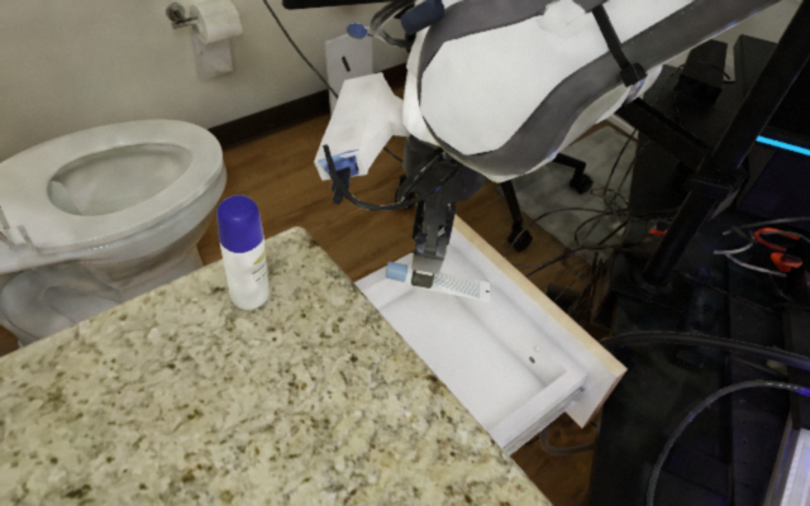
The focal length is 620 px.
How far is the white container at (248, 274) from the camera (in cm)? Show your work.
Physical size ≈ 3.6 cm
Opposite edges: (226, 278), (266, 272)
Size in the image = √((266 − 226)² + (278 − 272)²) = 40 px
Depth = focal length × physical size / size in the image = 620 × 3.6 / 40 = 55.8 cm
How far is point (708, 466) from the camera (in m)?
0.66
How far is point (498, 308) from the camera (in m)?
0.73
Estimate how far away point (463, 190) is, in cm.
51.6
